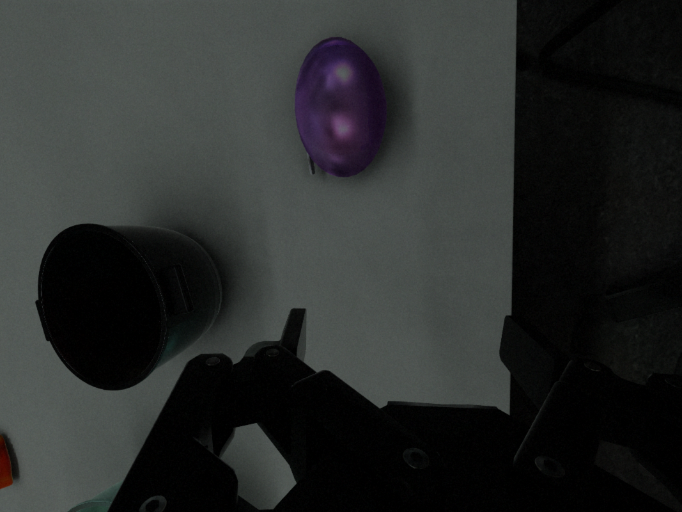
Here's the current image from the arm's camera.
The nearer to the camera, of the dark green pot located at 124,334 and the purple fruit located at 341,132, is the purple fruit.
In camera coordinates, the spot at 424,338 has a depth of 27.5 centimeters.
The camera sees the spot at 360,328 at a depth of 28.5 centimeters.
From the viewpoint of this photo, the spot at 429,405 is 9.9 centimeters away.
